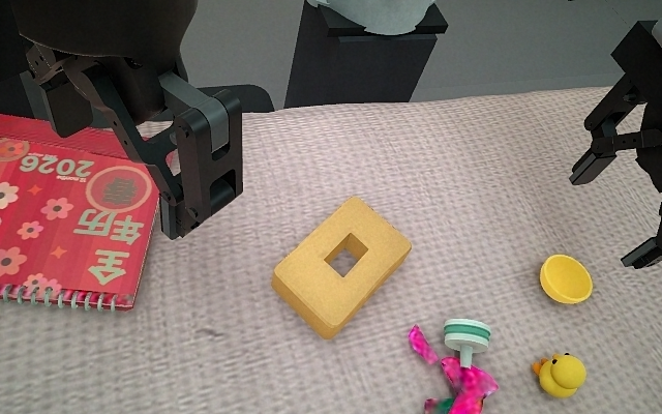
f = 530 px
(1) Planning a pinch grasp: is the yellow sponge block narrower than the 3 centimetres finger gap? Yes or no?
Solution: No
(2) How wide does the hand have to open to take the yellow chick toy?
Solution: 3.8 centimetres
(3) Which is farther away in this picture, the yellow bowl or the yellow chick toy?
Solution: The yellow bowl
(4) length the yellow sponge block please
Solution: 11.6 centimetres
